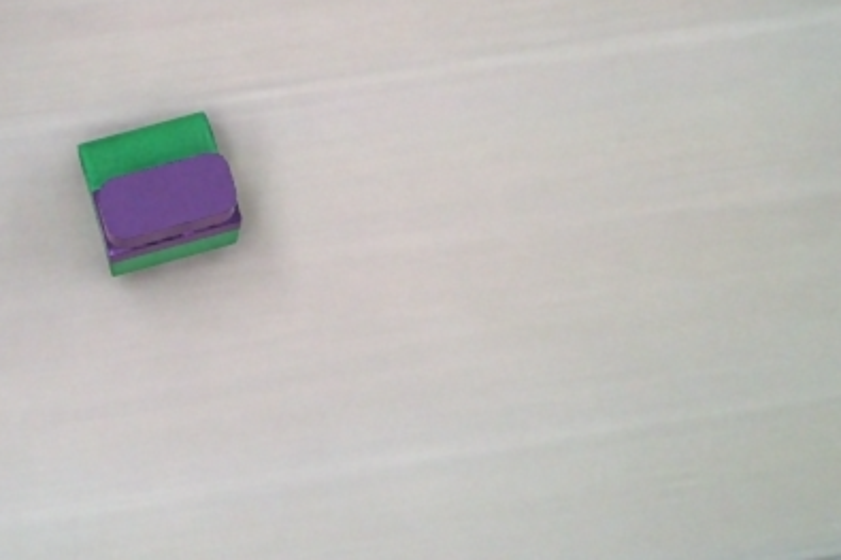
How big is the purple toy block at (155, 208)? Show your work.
Physical span ~ 6.5 cm
Edge pixels: (100, 224), (234, 187)
Apparent span = sqrt((234 - 100)**2 + (224 - 187)**2) = 139 px
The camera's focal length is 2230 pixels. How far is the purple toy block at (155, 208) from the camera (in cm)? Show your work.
Depth = focal length * physical span / apparent span = 2230 * 6.5 / 139 = 104.3 cm
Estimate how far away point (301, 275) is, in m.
1.070
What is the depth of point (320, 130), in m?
1.087
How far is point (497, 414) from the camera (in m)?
1.061
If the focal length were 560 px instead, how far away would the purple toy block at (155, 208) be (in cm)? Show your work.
Depth = focal length * physical span / apparent span = 560 * 6.5 / 139 = 26.2 cm
